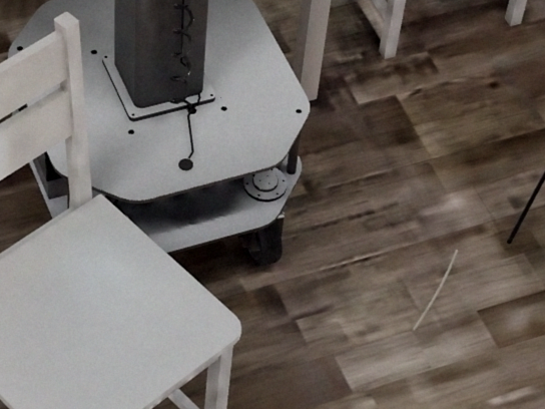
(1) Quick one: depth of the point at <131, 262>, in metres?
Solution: approx. 3.00m
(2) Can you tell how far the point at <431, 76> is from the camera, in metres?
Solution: approx. 3.95m
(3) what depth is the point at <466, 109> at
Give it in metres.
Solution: approx. 3.89m
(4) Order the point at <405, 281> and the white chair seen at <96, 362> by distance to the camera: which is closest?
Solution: the white chair seen at <96, 362>
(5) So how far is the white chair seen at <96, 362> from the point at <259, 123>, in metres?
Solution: approx. 0.64m
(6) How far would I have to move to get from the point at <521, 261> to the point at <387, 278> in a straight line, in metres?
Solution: approx. 0.29m
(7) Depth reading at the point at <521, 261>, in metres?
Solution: approx. 3.63m
